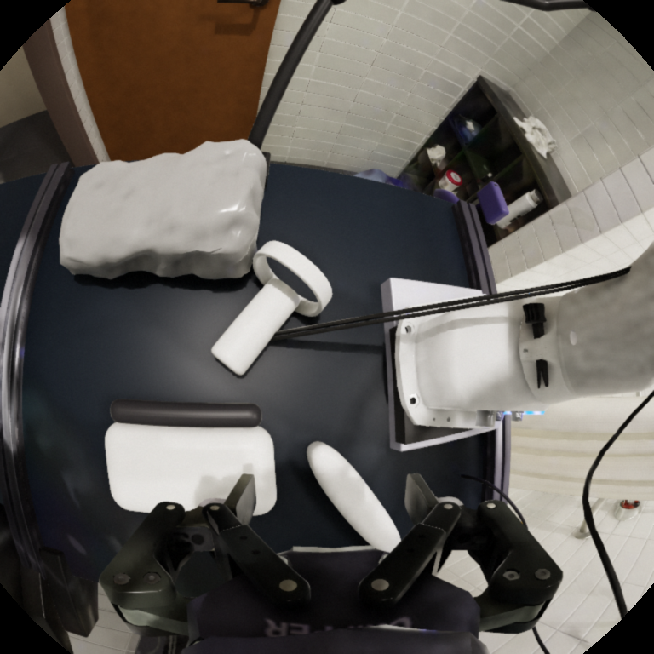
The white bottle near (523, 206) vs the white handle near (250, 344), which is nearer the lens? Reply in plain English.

The white handle, by the look of it.

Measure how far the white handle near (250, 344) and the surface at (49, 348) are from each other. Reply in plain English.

It's about 0.261 metres.

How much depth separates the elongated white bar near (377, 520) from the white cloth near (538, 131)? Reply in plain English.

Around 0.460 metres, I think.

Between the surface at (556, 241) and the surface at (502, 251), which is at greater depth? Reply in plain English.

It would be the surface at (502, 251).

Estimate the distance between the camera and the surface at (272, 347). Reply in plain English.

Close to 0.312 metres.

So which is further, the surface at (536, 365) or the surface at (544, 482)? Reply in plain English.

The surface at (544, 482) is the more distant one.

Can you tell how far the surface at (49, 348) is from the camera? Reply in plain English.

0.227 metres from the camera.

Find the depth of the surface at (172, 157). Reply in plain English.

0.239 metres or so.

